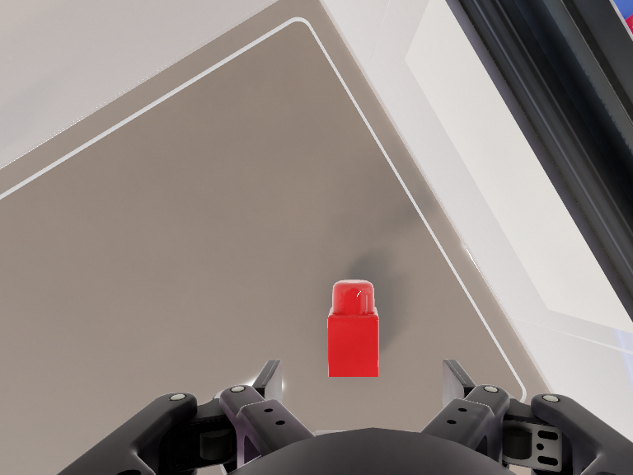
The red block seen at column 357, row 311 is approximately 31 mm in width.
The longest side of the red block seen at column 357, row 311 is approximately 59 mm.
